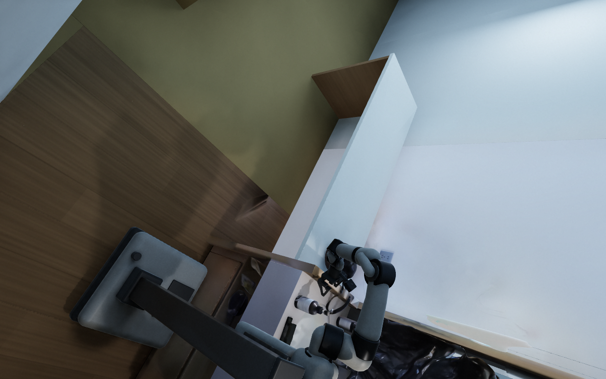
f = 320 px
**Question:** Which is more close to camera, the spot at pixel (x=289, y=358) or the dark pump bottle at (x=303, y=305)?
**Answer:** The spot at pixel (x=289, y=358).

**Question:** dist the dark pump bottle at (x=303, y=305) to the spot at pixel (x=318, y=155)? Roughly is fine. Say it as you would aloud.
**Answer:** One hundred sixty-five centimetres.

**Question:** When you look at this photo, can you tell me which of the two, the spot at pixel (x=472, y=128) or the spot at pixel (x=161, y=279), is positioned farther away from the camera that took it?
**Answer:** The spot at pixel (x=472, y=128).

